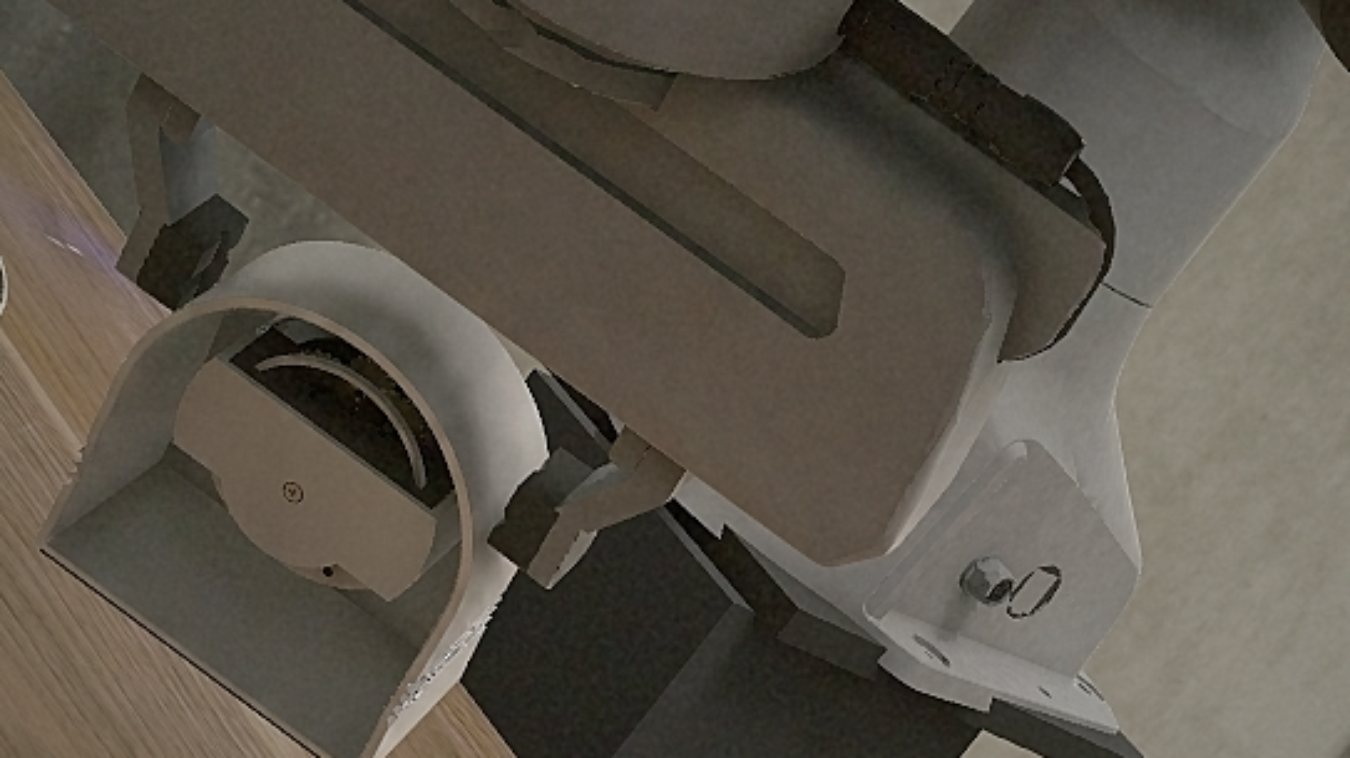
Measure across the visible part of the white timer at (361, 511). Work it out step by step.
Physical size ~ 8.6 cm
Opposite edges: (135, 343), (494, 610)
Apparent size = sqrt((494 - 135)**2 + (610 - 343)**2) = 447 px
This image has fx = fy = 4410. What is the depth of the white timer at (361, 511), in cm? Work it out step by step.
Depth = focal length * physical size / apparent size = 4410 * 8.6 / 447 = 84.8 cm
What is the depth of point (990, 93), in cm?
73.6
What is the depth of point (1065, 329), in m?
0.75
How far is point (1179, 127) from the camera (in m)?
1.42
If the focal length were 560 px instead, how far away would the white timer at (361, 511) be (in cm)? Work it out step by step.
Depth = focal length * physical size / apparent size = 560 * 8.6 / 447 = 10.8 cm
